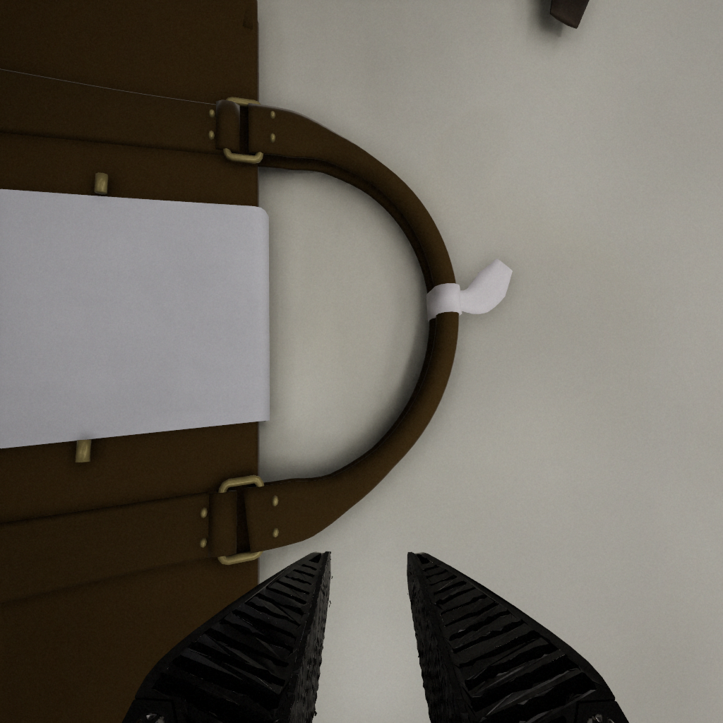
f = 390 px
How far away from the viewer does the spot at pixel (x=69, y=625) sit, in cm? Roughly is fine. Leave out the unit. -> 16
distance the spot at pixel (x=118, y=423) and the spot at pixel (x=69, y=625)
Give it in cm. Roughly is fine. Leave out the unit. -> 8
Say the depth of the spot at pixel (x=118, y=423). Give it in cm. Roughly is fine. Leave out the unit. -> 17
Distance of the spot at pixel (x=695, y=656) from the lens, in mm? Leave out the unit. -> 232
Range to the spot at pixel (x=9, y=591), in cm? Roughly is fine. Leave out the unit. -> 15
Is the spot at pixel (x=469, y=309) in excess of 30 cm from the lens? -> Nope
